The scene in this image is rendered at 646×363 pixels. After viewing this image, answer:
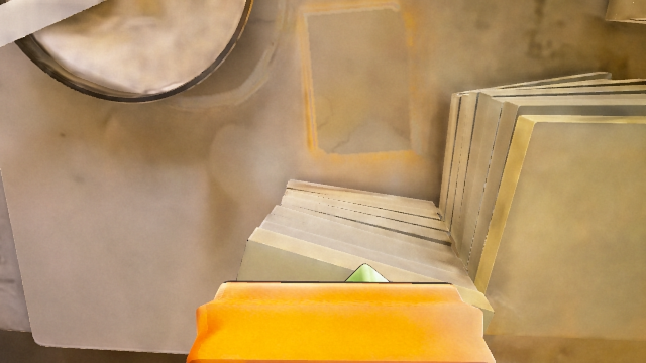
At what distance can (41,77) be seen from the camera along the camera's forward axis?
0.958 ft

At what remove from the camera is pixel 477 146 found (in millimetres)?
233

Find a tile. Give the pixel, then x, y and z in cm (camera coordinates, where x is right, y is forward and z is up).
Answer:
(629, 105), at (13.7, 19.4, 3.4)

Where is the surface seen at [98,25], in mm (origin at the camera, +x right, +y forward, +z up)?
(-136, 263, 94)

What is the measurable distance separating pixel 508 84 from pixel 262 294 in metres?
0.242

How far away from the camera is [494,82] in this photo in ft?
0.933

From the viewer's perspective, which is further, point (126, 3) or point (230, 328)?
point (126, 3)

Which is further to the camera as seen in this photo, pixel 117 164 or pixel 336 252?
pixel 117 164

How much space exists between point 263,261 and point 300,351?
0.085 metres

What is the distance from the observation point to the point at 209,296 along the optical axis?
33.6 cm

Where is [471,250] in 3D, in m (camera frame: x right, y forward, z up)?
(0.078, 0.229, -0.036)

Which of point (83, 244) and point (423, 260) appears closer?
point (423, 260)

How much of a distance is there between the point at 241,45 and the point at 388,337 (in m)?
0.236

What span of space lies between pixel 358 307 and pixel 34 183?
12.03 inches

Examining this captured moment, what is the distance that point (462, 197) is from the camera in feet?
0.827

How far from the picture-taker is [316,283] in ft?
0.369

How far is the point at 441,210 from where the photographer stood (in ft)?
0.957

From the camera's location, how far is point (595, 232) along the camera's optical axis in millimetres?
196
